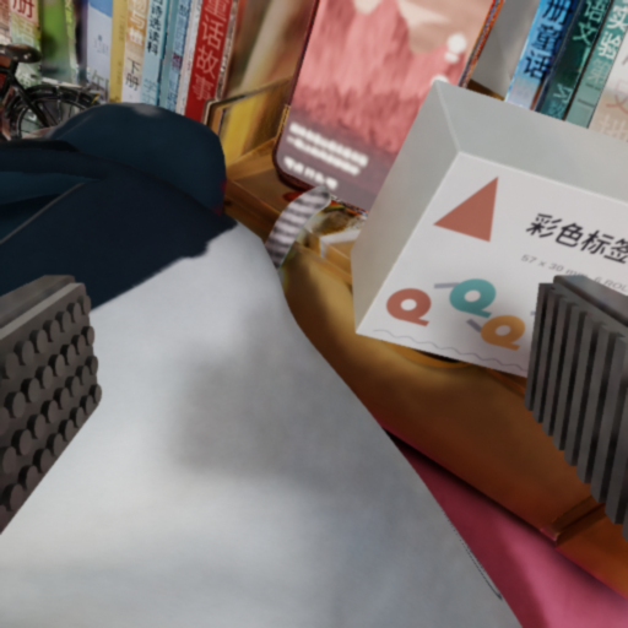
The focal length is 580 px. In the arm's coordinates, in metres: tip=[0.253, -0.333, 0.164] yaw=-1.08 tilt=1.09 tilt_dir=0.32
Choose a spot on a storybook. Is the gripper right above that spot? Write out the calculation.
Storybook: pixel (160, 60)
Going straight down, the gripper lands at: (219, 517)
Error right in the image ≈ -0.059 m
Error up in the image ≈ 0.238 m
Image right, in the arm's axes = (cos(yaw), sin(yaw)) = (cos(-1.08), sin(-1.08)) = (0.471, -0.882)
Image up, in the arm's axes = (-sin(yaw), cos(yaw)) = (0.882, 0.471)
Move = error right · image right + error up · image up = -0.059 · (0.471, -0.882) + 0.238 · (0.882, 0.471) = (0.182, 0.164) m
Goal = tip + move = (0.253, -0.333) + (0.182, 0.164) = (0.435, -0.169) m
Length of the move = √(0.182² + 0.164²) = 0.245 m
Lined up (within 0.02 m)? 0.245 ≥ 0.02, so no
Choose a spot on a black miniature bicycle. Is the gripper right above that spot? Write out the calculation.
Black miniature bicycle: pixel (57, 96)
Going straight down, the gripper lands at: (219, 517)
Error right in the image ≈ -0.114 m
Error up in the image ≈ 0.251 m
Image right, in the arm's axes = (cos(yaw), sin(yaw)) = (cos(-1.08), sin(-1.08)) = (0.471, -0.882)
Image up, in the arm's axes = (-sin(yaw), cos(yaw)) = (0.882, 0.471)
Move = error right · image right + error up · image up = -0.114 · (0.471, -0.882) + 0.251 · (0.882, 0.471) = (0.168, 0.219) m
Goal = tip + move = (0.253, -0.333) + (0.168, 0.219) = (0.421, -0.114) m
Length of the move = √(0.168² + 0.219²) = 0.276 m
Lined up (within 0.02 m)? 0.276 ≥ 0.02, so no
